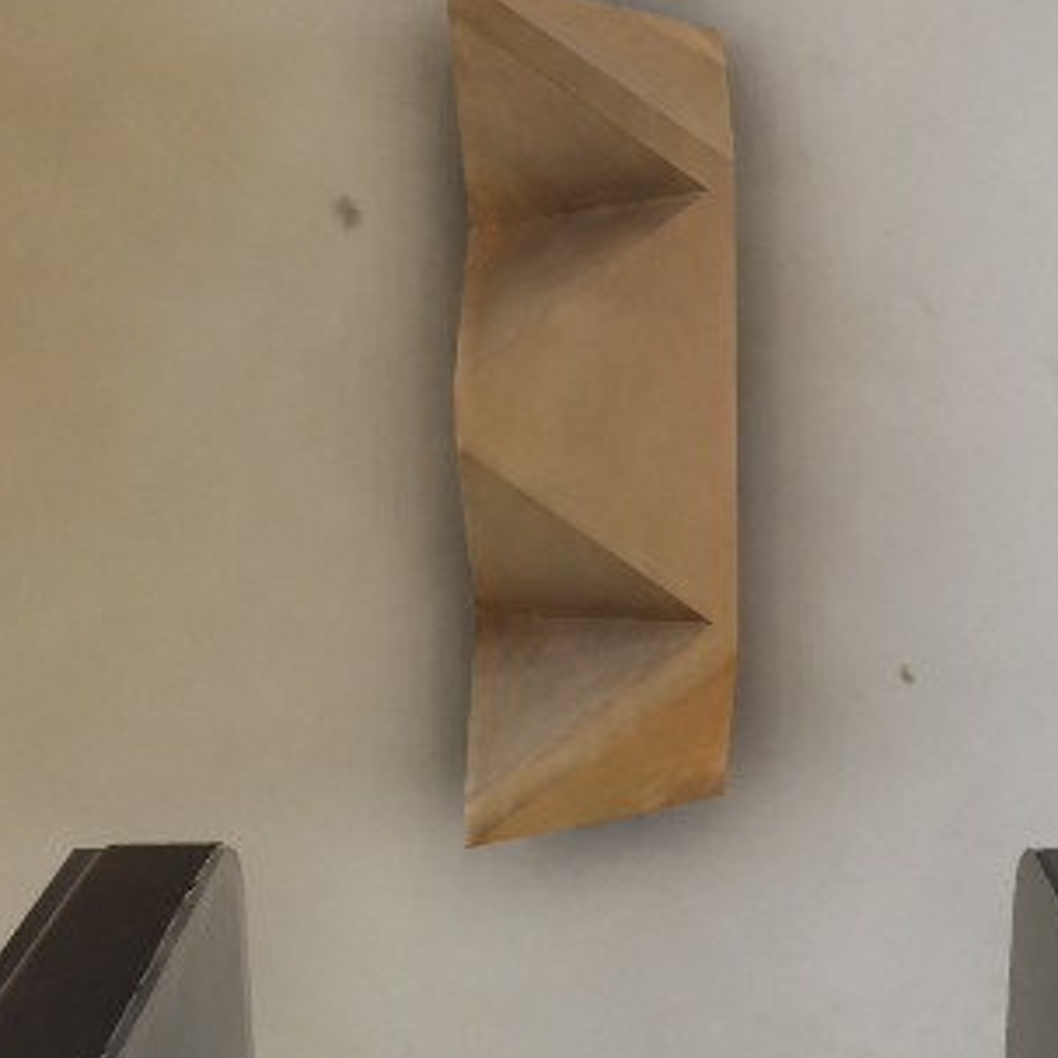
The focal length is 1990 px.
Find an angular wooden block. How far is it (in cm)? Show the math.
Location: (630, 494)
Opposite edges: (589, 0), (603, 819)
Size in pixels = √((603 - 589)² + (819 - 0)²) = 819 px
True size ≈ 6.2 cm
Depth = focal length · true size / size in pixels = 1990 · 6.2 / 819 = 15.1 cm
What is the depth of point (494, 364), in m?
0.15
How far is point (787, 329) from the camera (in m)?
0.17
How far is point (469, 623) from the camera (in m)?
0.17
